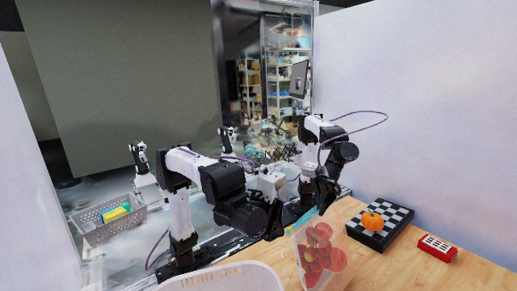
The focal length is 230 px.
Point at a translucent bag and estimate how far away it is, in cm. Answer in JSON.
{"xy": [308, 234], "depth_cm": 65.5}
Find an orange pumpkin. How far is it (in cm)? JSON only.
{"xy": [376, 225], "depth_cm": 87.8}
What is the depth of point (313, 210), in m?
0.727
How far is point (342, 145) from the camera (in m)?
0.656
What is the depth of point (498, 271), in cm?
75.1
